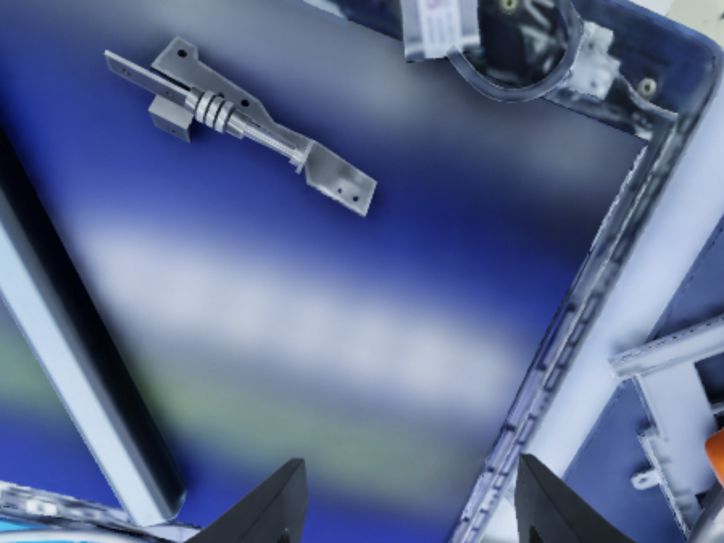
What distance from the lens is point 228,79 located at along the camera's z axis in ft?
0.49

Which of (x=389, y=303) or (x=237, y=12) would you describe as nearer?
(x=237, y=12)

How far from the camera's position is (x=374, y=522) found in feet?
0.66

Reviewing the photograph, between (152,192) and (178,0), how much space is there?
0.186ft

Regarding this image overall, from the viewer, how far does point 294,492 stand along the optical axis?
100mm

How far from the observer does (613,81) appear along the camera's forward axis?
0.457 feet

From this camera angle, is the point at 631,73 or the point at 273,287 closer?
the point at 631,73

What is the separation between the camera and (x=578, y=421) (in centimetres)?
19.1

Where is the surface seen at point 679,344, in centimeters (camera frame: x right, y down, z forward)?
(12.0, 2.7, 16.2)

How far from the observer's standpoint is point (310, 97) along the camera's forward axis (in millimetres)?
149

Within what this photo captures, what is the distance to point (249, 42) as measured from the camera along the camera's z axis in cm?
14.6

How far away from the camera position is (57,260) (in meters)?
0.17

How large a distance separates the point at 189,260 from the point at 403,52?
9.8 cm

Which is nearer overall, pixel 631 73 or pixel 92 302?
pixel 631 73

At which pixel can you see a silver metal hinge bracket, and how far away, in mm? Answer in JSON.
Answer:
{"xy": [336, 173], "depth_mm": 150}

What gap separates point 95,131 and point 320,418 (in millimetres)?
123

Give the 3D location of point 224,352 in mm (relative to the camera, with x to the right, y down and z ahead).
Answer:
(-49, 30, 181)

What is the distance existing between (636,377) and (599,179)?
80mm
